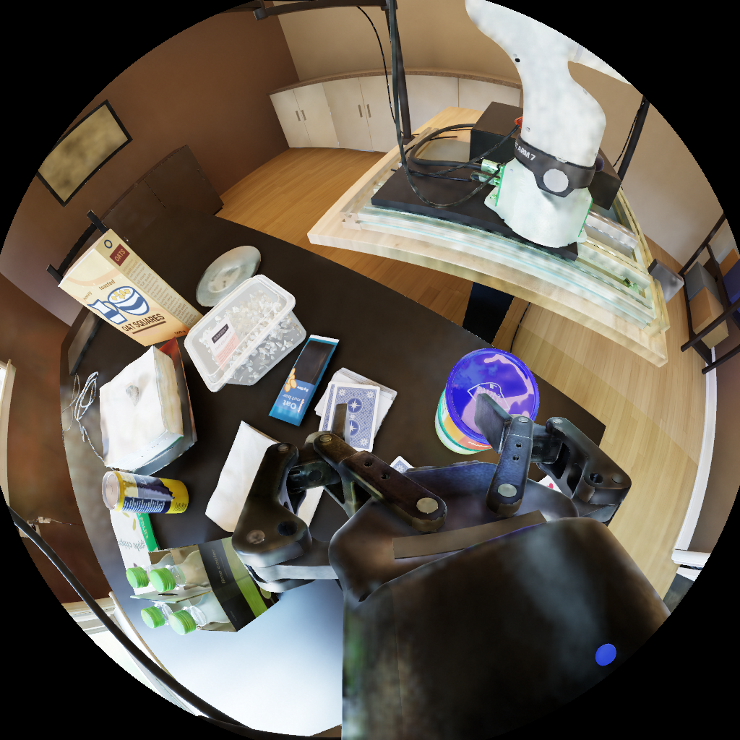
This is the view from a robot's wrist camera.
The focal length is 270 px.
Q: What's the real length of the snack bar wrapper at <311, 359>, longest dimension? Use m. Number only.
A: 0.14
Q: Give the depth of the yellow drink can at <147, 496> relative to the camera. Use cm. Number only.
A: 25
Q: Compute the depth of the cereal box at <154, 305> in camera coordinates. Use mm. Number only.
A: 365
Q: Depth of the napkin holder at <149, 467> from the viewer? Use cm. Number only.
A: 34
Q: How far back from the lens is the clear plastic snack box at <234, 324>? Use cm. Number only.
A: 36
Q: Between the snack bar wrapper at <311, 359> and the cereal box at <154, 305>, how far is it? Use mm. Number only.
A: 325
